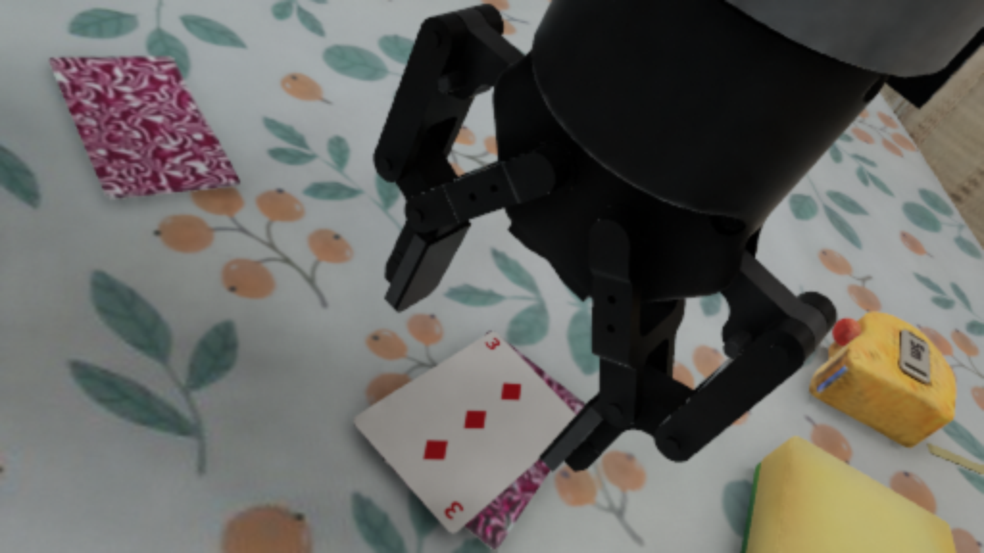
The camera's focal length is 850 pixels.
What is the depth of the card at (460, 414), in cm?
34.2
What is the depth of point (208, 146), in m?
0.385
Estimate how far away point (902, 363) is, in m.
0.438
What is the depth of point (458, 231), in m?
0.284
